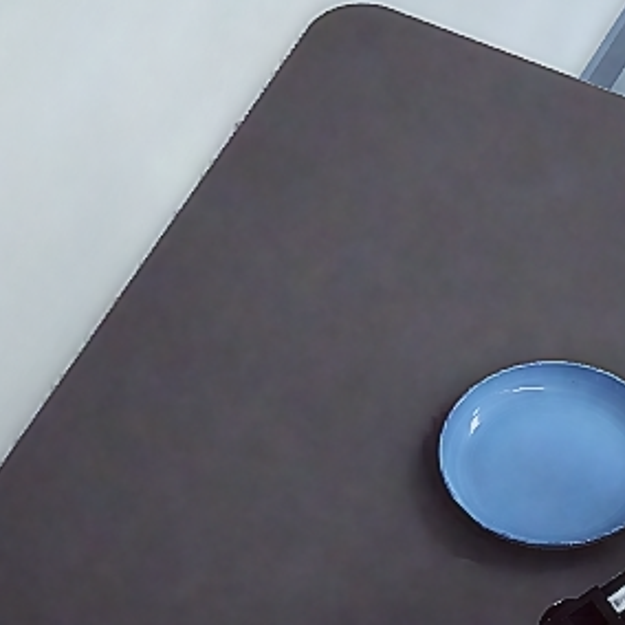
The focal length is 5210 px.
How far away does the blue plate at pixel (x=586, y=439) sit from the point where this was shot?
(a) 8.5 meters
(b) 15.9 meters
(c) 4.5 meters
(d) 2.4 meters
(c)

What's the depth of point (x=280, y=322) in this frame?
(a) 6.7 meters
(b) 4.6 meters
(b)

Let me know the depth of point (x=23, y=185).
(a) 8.7 meters
(b) 4.3 meters
(b)

